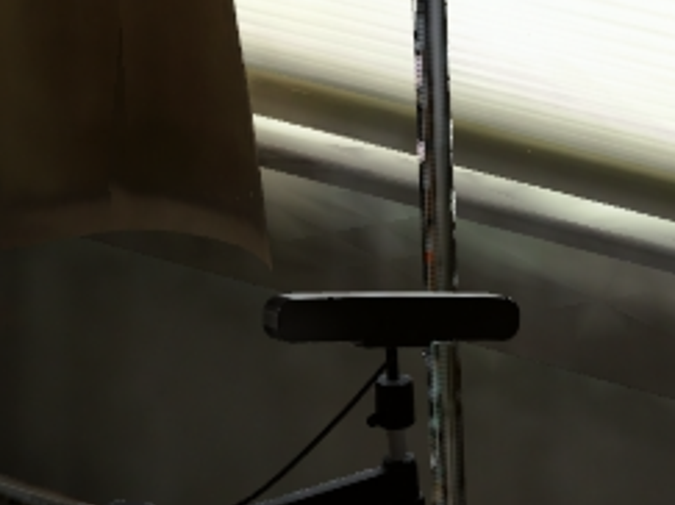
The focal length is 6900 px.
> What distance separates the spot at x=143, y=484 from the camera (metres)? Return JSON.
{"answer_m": 6.81}
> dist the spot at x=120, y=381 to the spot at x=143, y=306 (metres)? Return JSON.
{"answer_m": 0.09}
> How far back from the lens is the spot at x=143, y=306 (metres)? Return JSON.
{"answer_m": 6.73}
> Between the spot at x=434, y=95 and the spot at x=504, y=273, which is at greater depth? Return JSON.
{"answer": "spot at x=504, y=273"}
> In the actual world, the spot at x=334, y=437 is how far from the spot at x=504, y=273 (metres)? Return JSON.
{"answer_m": 0.36}
